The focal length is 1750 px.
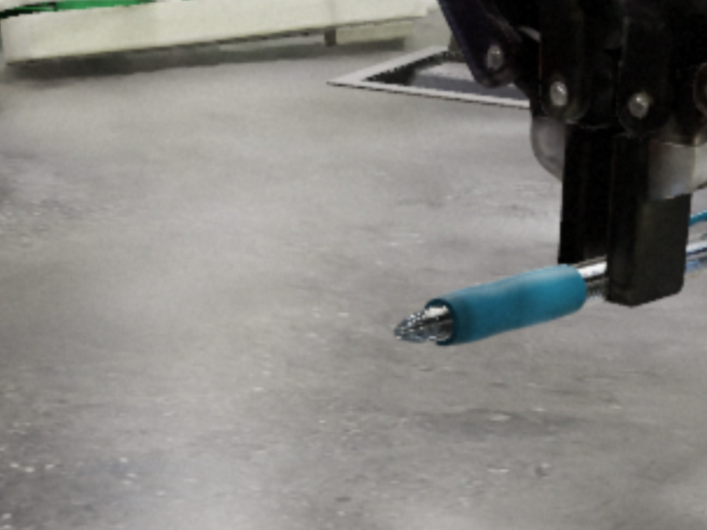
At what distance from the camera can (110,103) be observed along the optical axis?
90.1 cm

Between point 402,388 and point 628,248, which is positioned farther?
point 402,388

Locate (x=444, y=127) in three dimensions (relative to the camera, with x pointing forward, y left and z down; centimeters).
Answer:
(86.0, -4.5, -6.8)

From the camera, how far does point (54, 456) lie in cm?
47.3

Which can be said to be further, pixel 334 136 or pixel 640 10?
pixel 334 136

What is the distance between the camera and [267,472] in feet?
1.522

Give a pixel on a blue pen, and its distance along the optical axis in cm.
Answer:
(435, 323), 34.0 cm

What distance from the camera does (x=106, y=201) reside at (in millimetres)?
720

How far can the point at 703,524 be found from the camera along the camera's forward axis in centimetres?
43.7

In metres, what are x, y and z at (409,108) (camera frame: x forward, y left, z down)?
(0.900, -0.029, -0.080)

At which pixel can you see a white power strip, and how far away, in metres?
(388,10), 1.047 metres

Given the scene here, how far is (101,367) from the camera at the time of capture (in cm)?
53.7

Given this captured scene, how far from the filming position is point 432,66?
3.409 feet

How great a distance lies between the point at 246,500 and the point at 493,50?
13.6 cm

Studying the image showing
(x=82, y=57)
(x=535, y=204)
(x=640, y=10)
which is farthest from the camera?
(x=82, y=57)

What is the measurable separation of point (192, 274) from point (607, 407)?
0.181 m

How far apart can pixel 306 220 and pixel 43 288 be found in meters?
0.127

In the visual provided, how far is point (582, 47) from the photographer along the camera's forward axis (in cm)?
37.1

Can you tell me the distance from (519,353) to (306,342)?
0.223 ft
